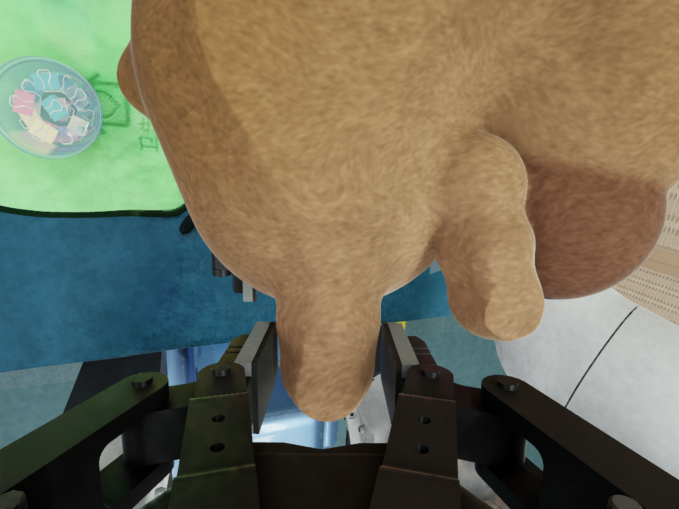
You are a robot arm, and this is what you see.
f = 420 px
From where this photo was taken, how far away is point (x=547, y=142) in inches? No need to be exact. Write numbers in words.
Five inches
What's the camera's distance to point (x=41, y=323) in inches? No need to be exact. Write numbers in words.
Twenty-four inches
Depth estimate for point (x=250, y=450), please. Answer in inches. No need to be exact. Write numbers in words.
Three inches
